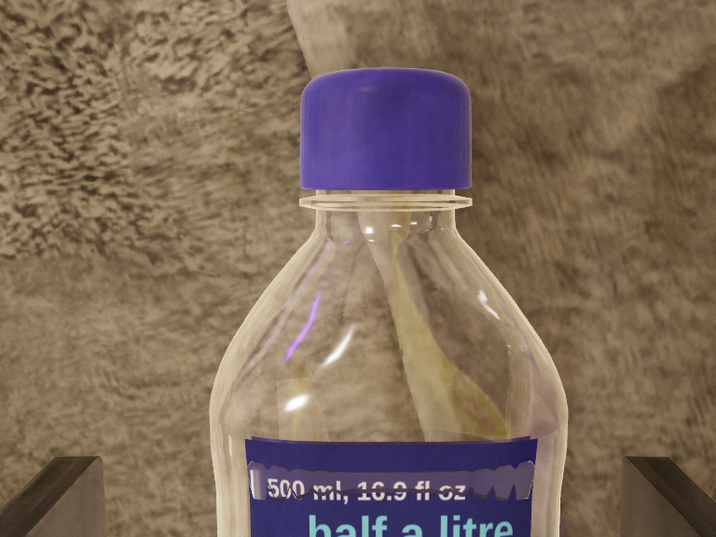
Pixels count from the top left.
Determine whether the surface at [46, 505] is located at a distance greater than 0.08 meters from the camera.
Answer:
Yes.
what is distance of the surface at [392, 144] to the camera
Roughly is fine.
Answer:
0.12 meters.
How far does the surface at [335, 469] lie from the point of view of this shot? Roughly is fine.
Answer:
0.11 meters.
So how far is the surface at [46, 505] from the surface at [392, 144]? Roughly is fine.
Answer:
0.07 meters.
